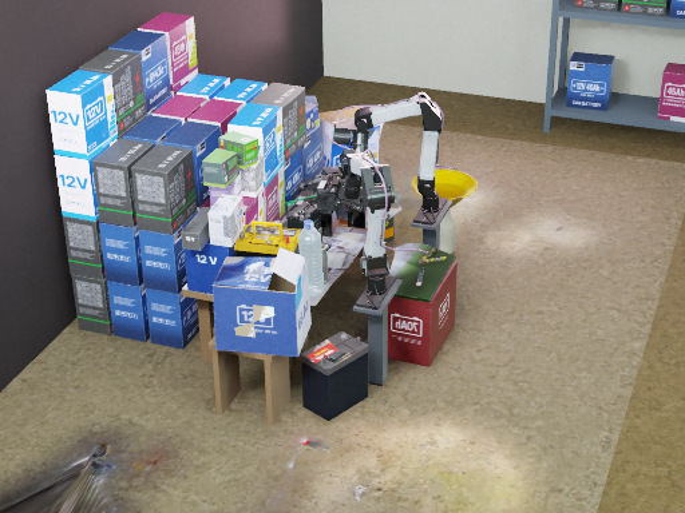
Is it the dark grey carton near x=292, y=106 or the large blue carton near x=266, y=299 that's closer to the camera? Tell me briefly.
The large blue carton is nearer the lens.
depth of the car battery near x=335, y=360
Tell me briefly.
It's 4.18 m away.
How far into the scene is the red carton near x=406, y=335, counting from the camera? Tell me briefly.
Somewhere near 4.49 m.
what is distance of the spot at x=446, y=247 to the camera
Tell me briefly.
Estimated at 5.18 m.
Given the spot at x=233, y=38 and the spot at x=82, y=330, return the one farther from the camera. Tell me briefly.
The spot at x=233, y=38.
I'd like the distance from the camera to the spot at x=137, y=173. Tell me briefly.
The spot at x=137, y=173 sits about 4.32 m away.
